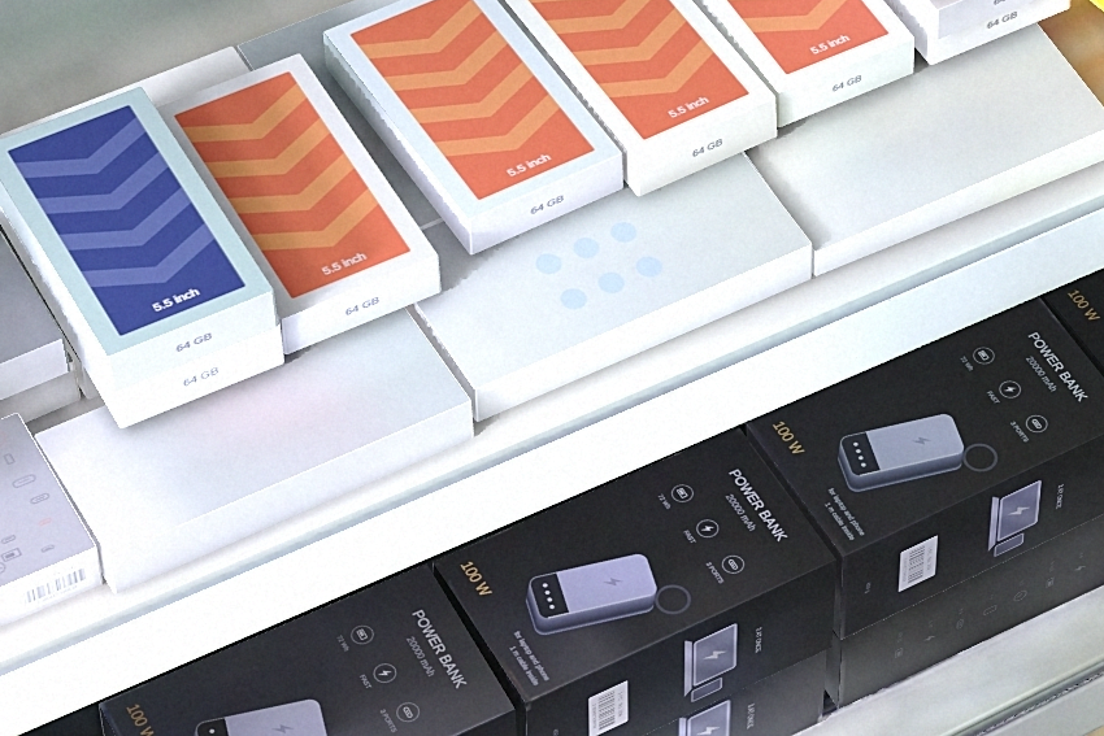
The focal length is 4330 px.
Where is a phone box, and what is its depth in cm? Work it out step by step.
Pixel: (164, 299)
Endpoints: (49, 286), (209, 190)
Size in the image = sqrt((209 - 49)^2 + (286 - 190)^2) = 187 px
Physical size ≈ 8.5 cm
Depth = focal length * physical size / size in the image = 4330 * 8.5 / 187 = 196.8 cm
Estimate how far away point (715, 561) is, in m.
2.198
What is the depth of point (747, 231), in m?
2.053
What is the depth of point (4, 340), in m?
1.966
